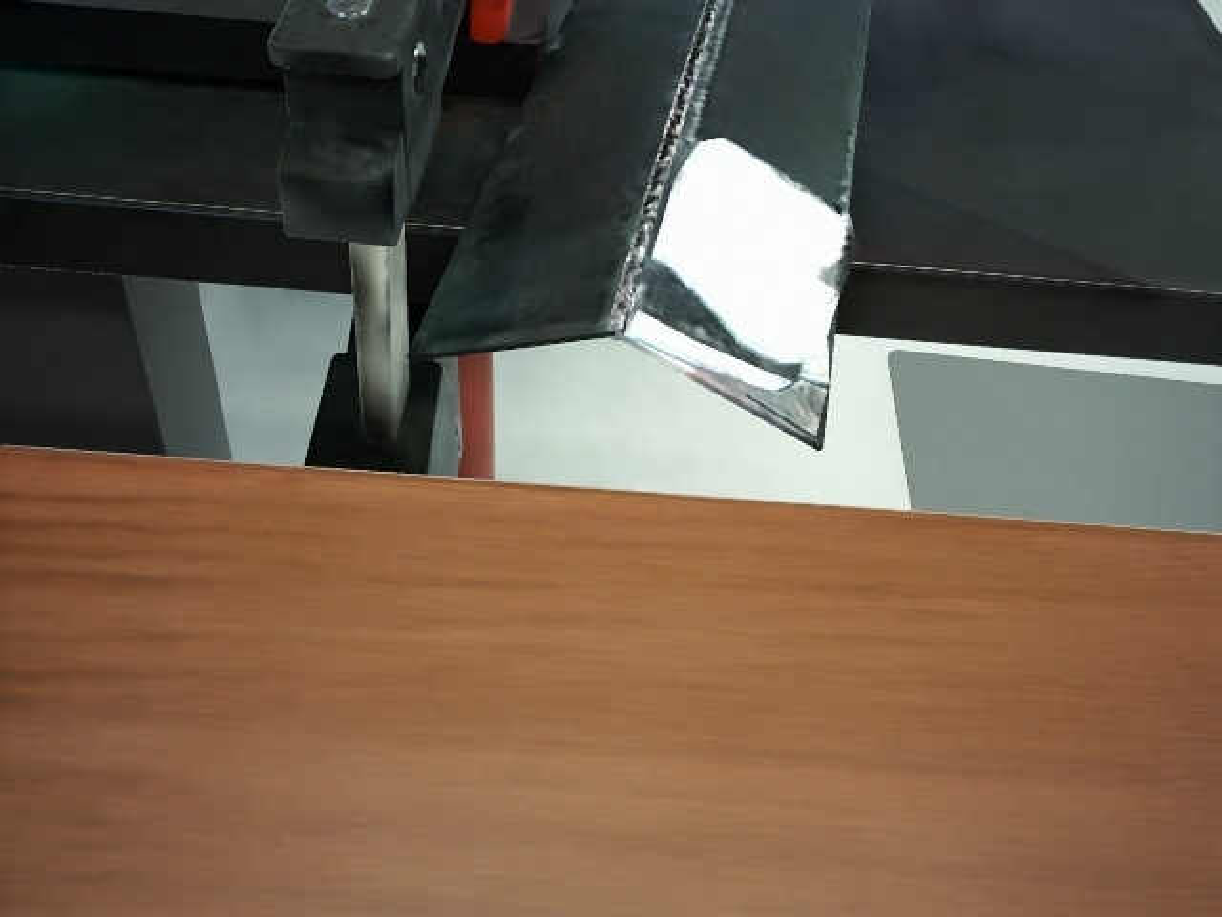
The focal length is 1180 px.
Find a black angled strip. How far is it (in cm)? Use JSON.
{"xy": [713, 234], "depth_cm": 18.0}
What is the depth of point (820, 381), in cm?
17.4
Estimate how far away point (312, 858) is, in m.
0.09
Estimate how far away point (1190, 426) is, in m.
1.25
